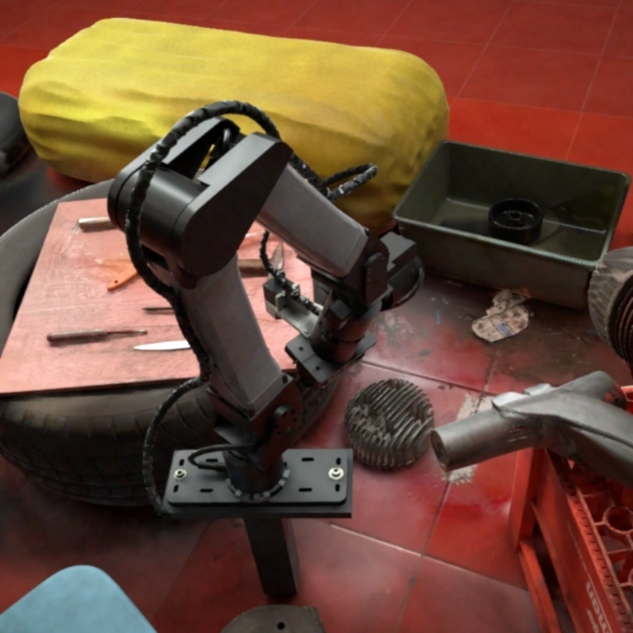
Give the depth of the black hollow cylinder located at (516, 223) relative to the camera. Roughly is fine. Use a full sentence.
From where the picture was taken, the black hollow cylinder located at (516, 223) is about 57 inches away.

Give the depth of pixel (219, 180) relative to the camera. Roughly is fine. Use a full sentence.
From where the picture was taken, pixel (219, 180) is about 22 inches away.

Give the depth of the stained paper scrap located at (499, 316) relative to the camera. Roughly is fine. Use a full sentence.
From where the picture was taken, the stained paper scrap located at (499, 316) is about 52 inches away.

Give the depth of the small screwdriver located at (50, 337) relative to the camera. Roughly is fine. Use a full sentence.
From where the picture was taken, the small screwdriver located at (50, 337) is about 41 inches away.

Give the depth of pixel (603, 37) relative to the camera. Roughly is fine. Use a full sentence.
From where the picture was taken, pixel (603, 37) is about 80 inches away.

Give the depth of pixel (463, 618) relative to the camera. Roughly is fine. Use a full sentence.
From where the picture was taken, pixel (463, 618) is about 38 inches away.

